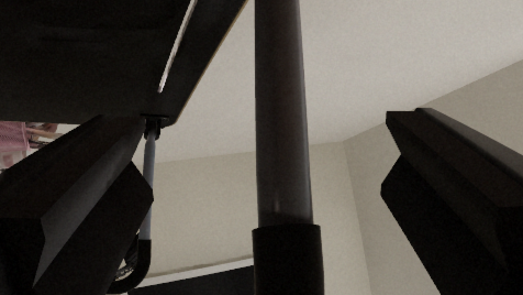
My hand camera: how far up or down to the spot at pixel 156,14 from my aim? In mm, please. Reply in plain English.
Around 37 mm up, I think.
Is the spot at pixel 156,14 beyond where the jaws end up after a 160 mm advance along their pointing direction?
yep
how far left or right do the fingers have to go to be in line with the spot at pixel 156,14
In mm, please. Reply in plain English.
I'd say 89 mm to the left.
